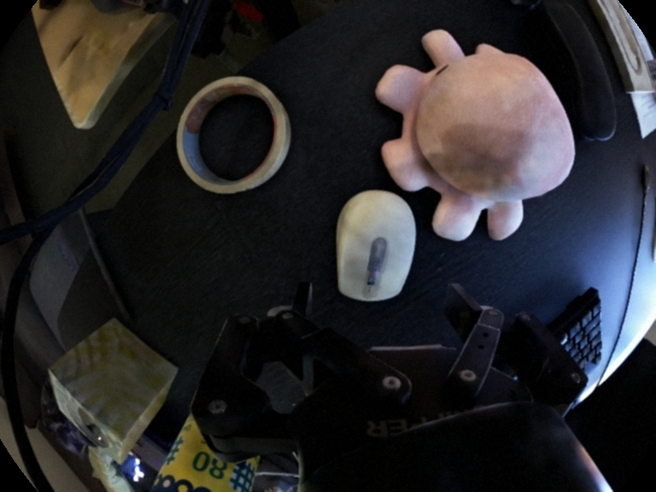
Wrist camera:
Operator: Estimate depth: the patterned tissue box at (x=112, y=386). Measure in cm.
Robot: about 18.3 cm
Operator: between the thin rod at (x=90, y=235) and the beige tape roll at (x=187, y=143) which is further from camera
Robot: the thin rod
Operator: What's the z-distance of point (x=491, y=114) from the camera, in cm?
Robot: about 10.8 cm
Operator: From where this photo was taken, how far away is the white computer mouse at (x=366, y=255), in cm?
Robot: about 19.0 cm
Operator: whether point (x=613, y=180) is farther from the viewer than the black glasses case at (x=586, y=118)
Robot: yes
Operator: Depth estimate for point (x=280, y=419), please. Measure in cm.
Robot: about 6.7 cm
Operator: point (x=371, y=4) further than 10 cm from cam
Robot: yes
